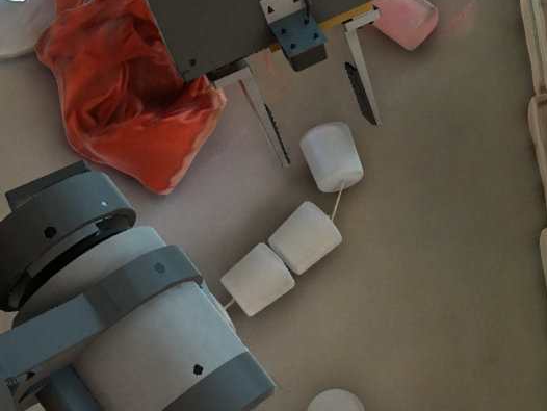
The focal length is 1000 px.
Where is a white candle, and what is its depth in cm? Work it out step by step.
Location: (336, 149)
Endpoints: (308, 164), (355, 149)
Size in pixels = sqrt((355 - 308)^2 + (164 - 149)^2) = 49 px
Physical size: about 3.5 cm
Depth = focal length * physical size / size in pixels = 1000 * 3.5 / 49 = 71.4 cm
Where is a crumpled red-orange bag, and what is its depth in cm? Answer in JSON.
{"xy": [141, 133], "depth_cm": 69.9}
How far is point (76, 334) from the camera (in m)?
0.309
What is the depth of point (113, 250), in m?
0.332
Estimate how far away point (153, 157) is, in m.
0.710
